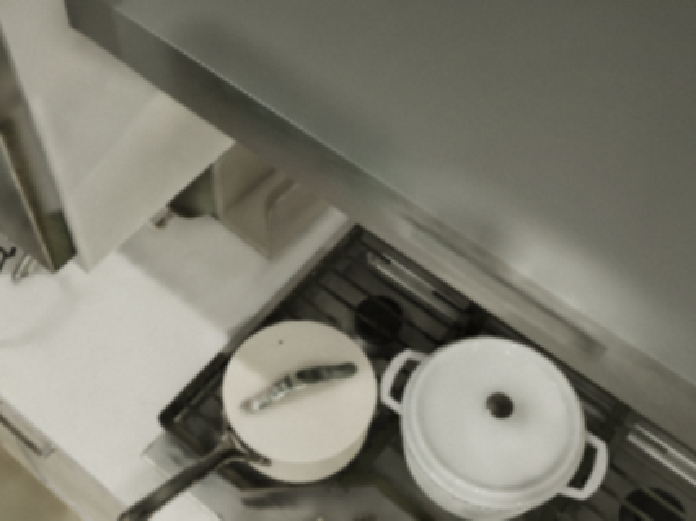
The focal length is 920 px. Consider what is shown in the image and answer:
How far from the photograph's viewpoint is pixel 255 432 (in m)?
1.178

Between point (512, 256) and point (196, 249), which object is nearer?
point (512, 256)

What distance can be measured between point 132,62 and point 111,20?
0.034 meters

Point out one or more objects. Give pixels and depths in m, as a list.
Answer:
- white pot (442,502): 1.215 m
- cream pot (273,471): 1.211 m

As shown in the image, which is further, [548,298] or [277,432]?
[277,432]

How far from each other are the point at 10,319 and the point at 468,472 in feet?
2.446

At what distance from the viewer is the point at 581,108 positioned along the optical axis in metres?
0.542

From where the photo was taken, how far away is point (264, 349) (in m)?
1.241

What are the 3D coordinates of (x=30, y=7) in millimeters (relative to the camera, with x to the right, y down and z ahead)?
(-224, -179, 645)

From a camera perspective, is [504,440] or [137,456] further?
[137,456]

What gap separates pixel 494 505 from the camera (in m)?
1.148

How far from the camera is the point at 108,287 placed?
1.462m

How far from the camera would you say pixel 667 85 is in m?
0.535

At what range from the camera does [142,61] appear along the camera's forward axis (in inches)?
25.48

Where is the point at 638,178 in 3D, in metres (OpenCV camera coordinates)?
(0.164, -0.047, 0.526)

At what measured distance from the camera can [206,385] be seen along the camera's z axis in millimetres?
1349

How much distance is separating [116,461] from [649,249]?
38.78 inches

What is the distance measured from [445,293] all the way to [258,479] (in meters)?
0.437
